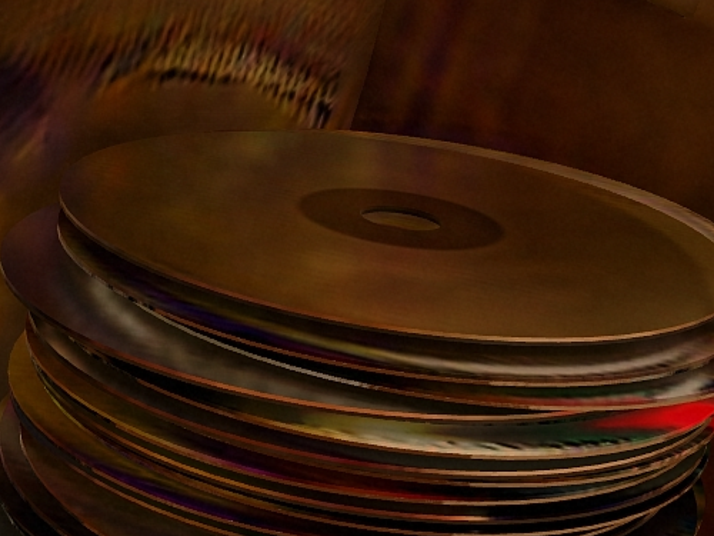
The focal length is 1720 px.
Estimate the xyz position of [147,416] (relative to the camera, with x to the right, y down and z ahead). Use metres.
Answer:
(-0.032, 0.023, 0.263)

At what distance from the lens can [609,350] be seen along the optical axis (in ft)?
0.863

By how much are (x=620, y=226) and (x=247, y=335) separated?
0.099m

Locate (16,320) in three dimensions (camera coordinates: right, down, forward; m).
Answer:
(-0.066, 0.010, 0.336)

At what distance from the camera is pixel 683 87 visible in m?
0.379

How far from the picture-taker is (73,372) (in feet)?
0.868

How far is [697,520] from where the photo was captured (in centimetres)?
30.4

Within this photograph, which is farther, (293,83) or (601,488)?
(293,83)

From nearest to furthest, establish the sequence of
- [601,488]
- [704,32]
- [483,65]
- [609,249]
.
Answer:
[601,488]
[609,249]
[704,32]
[483,65]

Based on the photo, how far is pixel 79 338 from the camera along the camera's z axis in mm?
255

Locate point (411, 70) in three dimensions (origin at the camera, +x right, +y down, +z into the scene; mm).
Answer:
(13, -47, 409)

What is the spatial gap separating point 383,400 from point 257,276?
0.031 meters

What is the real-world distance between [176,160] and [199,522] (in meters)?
0.088

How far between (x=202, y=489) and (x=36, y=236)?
0.211 ft

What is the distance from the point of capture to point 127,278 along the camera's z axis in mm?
265

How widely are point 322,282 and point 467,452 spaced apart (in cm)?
3.6

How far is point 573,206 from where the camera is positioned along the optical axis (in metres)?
0.330

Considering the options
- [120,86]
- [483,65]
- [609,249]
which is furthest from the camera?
[483,65]

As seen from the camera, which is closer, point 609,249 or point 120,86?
point 609,249

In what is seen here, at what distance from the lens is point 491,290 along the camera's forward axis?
0.889 ft

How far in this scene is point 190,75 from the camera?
350 millimetres

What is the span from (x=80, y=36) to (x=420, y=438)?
113mm

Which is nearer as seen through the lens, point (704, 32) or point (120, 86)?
point (120, 86)
